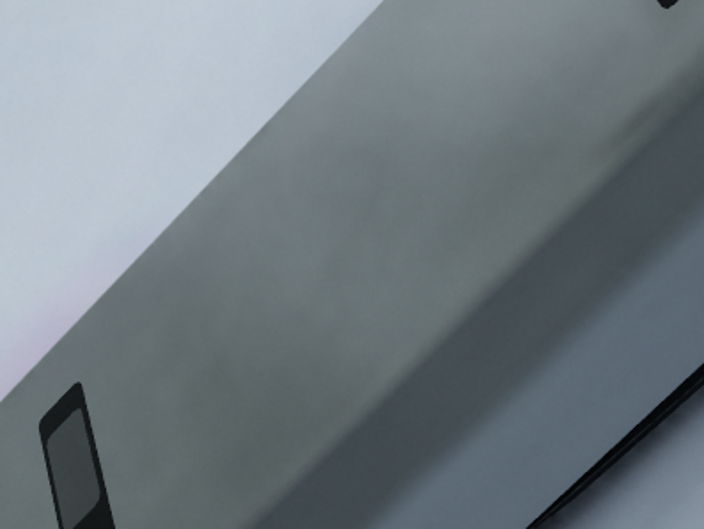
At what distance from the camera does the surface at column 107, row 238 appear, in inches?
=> About 10.8 in.
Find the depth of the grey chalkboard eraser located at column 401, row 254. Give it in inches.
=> 7.2 in.
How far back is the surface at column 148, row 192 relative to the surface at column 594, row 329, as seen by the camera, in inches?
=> My estimate is 4.0 in.
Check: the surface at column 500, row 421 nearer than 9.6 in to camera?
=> yes
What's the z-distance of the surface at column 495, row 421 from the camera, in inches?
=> Depth: 6.9 in.
